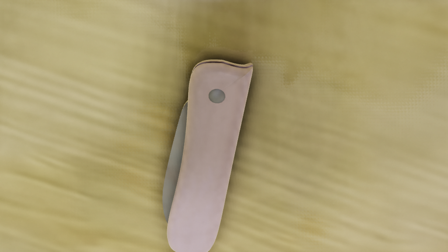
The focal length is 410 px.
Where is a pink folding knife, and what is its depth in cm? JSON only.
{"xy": [183, 208], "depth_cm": 16.0}
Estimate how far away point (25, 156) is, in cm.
16.3
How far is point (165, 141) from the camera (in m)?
0.155
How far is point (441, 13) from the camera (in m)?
0.123
